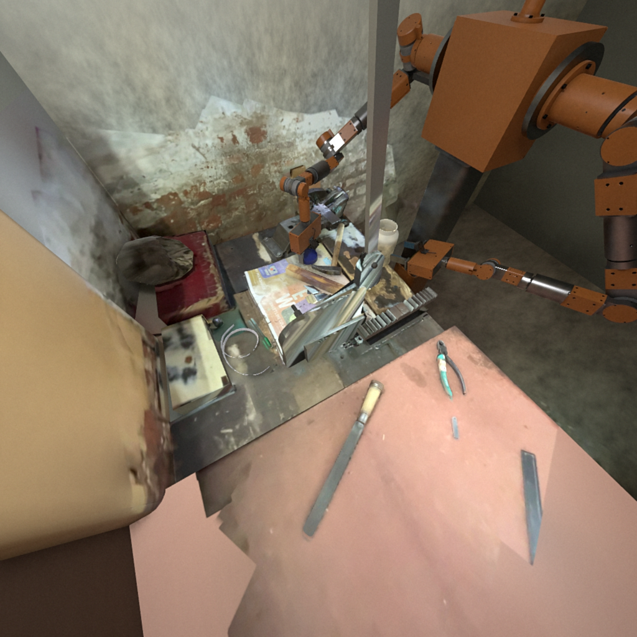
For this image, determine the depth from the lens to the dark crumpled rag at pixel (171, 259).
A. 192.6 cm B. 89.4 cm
B
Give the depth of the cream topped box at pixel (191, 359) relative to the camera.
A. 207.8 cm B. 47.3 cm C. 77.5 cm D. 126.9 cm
C
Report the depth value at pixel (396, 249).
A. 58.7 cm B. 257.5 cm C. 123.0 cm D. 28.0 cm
B
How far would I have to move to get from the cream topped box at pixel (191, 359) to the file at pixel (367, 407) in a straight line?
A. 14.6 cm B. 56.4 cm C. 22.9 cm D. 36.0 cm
B
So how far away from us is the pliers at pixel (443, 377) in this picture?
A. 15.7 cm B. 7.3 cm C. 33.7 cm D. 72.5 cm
D
